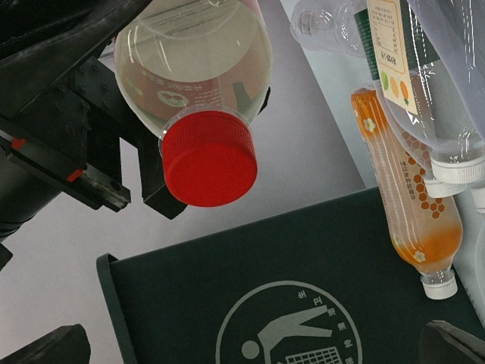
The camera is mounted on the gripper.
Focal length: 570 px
remaining TCP advance to the clear plastic bottle @ x=176, y=39, in millimeters?
Answer: 96 millimetres
What distance along the pointing axis separates the jaws from the surface at x=129, y=329, in millimeters?
Answer: 237 millimetres
left/right distance from the fingertips to the clear plastic bottle @ x=176, y=39
Use millimeters.
Answer: left: 25 millimetres
If the gripper were to line up with the surface at x=129, y=329, would it shift left or right?
Answer: left
